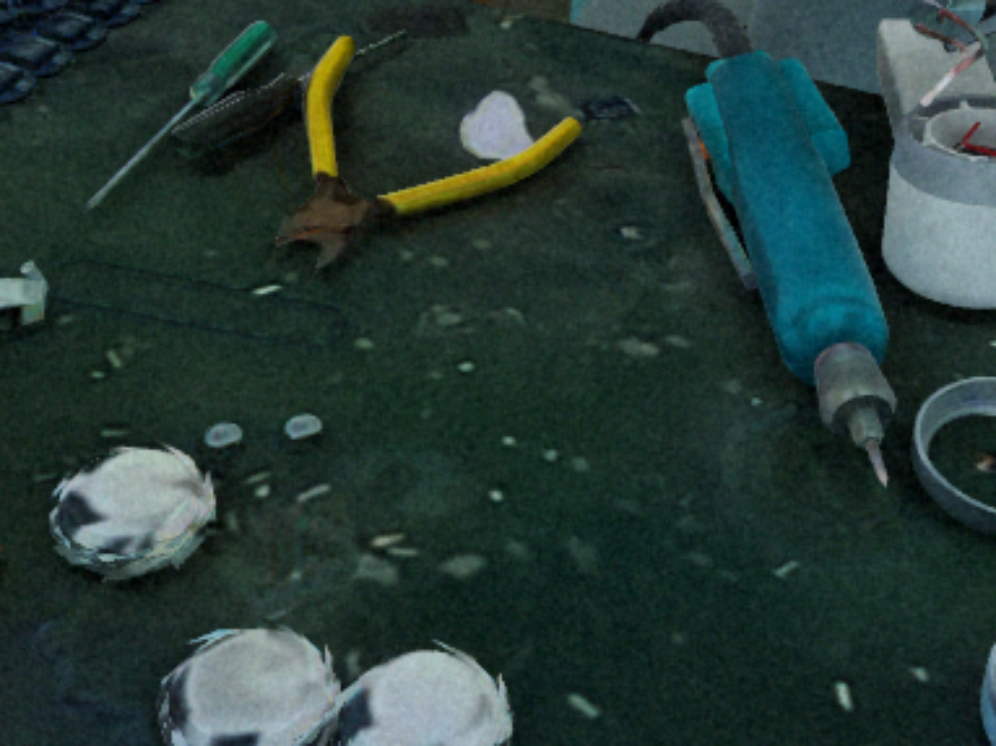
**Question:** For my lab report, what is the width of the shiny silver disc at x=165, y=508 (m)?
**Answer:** It's about 0.043 m across.

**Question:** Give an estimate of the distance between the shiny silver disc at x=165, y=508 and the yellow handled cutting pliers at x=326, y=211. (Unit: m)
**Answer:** 0.145 m or so.

